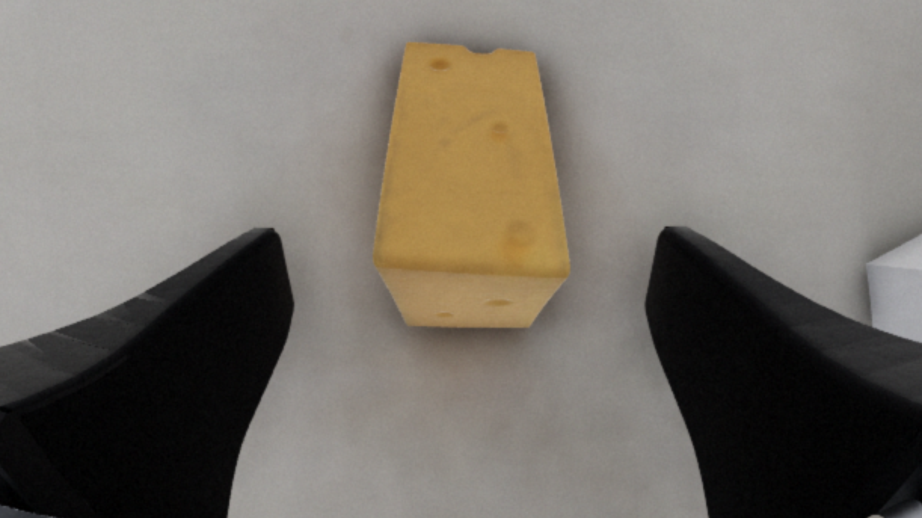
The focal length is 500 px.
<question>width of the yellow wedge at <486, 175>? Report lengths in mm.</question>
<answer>In reality, the yellow wedge at <486, 175> is 33 millimetres wide.</answer>
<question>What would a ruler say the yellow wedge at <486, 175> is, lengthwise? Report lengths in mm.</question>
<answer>The true length of the yellow wedge at <486, 175>, not its pixel size, is 68 millimetres.</answer>
